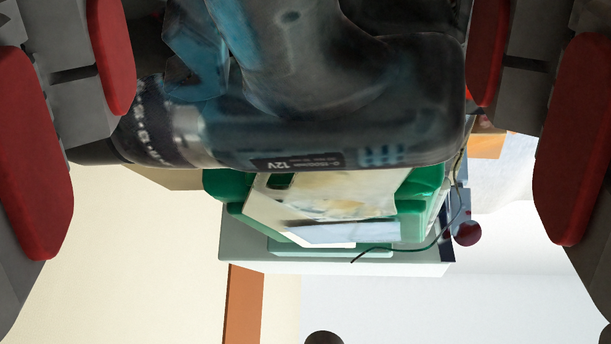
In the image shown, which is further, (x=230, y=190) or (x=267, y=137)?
(x=230, y=190)

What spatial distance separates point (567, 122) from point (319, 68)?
0.099 metres

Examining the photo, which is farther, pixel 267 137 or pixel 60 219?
pixel 267 137

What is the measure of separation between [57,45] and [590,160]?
10.4 cm

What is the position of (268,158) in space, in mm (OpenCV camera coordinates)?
(-16, -6, 201)

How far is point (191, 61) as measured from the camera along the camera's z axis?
17.0 cm

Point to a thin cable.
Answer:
[456,185]

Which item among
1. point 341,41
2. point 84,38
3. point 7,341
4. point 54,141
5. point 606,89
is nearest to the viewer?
point 606,89

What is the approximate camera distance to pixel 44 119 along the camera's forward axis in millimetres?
76

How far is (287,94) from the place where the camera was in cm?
16.9

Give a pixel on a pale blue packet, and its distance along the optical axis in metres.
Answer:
(352, 230), 0.641 metres

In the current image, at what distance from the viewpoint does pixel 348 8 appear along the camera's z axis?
194 mm

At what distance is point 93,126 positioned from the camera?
0.372ft

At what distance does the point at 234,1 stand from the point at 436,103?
0.084 metres

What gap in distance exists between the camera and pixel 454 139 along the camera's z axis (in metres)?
0.178

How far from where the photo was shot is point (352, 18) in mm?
201

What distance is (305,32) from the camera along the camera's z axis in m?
0.138

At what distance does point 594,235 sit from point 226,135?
15.5 cm

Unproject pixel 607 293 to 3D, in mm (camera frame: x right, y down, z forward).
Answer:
(41, 16, 62)
